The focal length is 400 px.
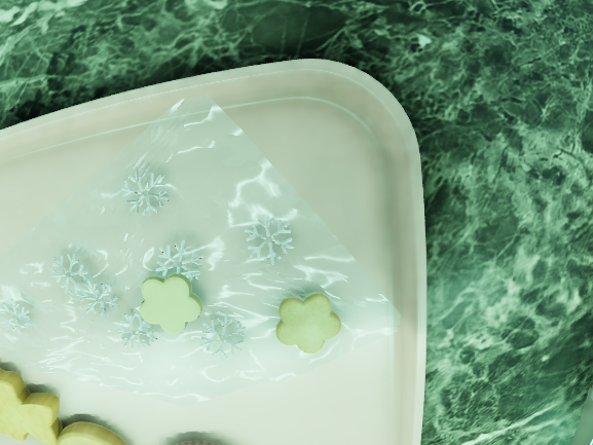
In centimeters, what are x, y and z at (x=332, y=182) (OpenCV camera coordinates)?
(1.1, -1.2, 12.4)

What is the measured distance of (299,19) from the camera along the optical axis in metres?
0.12

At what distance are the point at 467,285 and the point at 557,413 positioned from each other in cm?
9.9

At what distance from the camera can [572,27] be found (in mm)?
118

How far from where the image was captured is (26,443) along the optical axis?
14.3 cm

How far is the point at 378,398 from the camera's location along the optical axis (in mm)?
141

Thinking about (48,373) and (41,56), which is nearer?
(41,56)

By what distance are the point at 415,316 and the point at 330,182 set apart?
51 mm

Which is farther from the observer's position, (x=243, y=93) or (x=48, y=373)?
(x=48, y=373)

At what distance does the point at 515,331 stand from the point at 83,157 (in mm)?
172

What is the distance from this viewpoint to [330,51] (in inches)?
4.65

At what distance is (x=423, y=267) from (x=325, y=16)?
8.4 cm

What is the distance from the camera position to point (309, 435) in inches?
5.67

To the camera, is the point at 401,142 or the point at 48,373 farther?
the point at 48,373

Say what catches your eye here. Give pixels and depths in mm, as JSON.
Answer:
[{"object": "fish shaped cookie", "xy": [29, 410], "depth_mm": 128}, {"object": "clear wrapper", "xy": [141, 217], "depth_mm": 120}]

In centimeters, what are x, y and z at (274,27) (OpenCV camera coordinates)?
(-0.6, -6.1, 11.6)

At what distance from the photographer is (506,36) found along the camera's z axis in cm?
11.8

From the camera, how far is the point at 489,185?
0.13m
